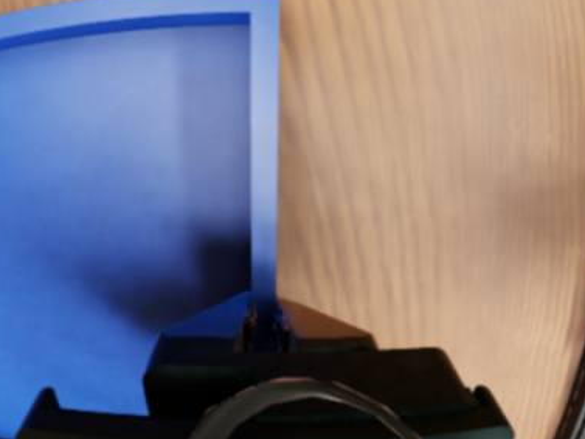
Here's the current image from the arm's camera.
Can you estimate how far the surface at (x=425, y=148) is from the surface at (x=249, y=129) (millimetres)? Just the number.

88

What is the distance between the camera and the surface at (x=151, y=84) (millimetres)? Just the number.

151

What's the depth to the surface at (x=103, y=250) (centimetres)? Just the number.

17.0

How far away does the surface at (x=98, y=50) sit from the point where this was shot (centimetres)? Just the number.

14.4

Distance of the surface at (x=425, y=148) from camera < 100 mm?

No

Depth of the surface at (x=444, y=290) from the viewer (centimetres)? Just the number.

22.8

